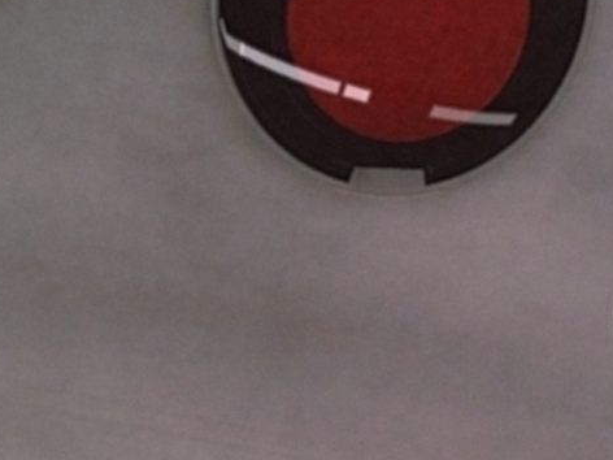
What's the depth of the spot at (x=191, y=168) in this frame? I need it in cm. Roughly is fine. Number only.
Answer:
13
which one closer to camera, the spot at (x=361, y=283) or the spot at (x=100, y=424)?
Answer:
spot at (x=361, y=283)
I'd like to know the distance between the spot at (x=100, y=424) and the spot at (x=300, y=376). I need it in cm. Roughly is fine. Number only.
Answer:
6
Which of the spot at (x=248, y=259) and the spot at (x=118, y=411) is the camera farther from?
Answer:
spot at (x=118, y=411)
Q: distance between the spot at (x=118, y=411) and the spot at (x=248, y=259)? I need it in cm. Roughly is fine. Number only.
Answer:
6
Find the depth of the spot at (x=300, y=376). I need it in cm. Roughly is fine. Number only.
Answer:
15
